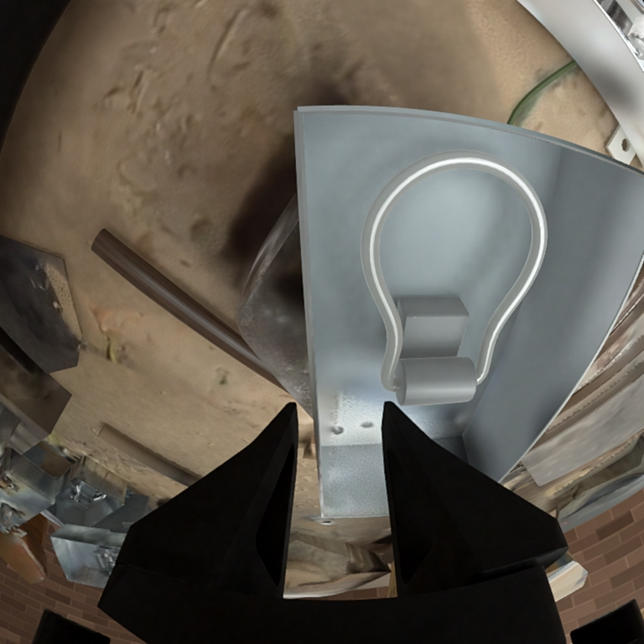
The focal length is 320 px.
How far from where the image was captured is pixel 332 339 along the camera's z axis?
0.14 metres

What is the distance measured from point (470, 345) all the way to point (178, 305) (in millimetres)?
176

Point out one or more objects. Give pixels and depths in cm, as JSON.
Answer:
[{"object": "dark scrap sheet", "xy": [54, 334], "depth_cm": 22.6}]

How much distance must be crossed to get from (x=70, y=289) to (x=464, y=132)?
279 mm

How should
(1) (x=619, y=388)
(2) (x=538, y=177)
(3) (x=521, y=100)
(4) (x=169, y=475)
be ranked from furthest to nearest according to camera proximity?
(4) (x=169, y=475), (1) (x=619, y=388), (3) (x=521, y=100), (2) (x=538, y=177)

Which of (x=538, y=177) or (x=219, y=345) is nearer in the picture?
(x=538, y=177)

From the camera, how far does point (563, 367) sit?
9.5cm

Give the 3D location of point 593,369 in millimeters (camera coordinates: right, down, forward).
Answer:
(248, 43, 212)

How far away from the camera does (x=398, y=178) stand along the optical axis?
0.08 metres

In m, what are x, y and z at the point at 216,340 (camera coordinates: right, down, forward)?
(-0.073, 0.013, 0.211)

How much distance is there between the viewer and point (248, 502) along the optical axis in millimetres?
51

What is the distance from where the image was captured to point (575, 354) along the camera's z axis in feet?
0.29

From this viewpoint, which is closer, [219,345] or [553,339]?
[553,339]

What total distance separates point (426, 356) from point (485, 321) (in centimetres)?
3.6

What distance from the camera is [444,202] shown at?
10.1cm

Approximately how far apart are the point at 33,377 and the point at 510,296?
0.43m

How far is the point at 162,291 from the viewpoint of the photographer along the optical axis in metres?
0.19

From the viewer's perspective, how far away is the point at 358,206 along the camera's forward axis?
10.4 cm
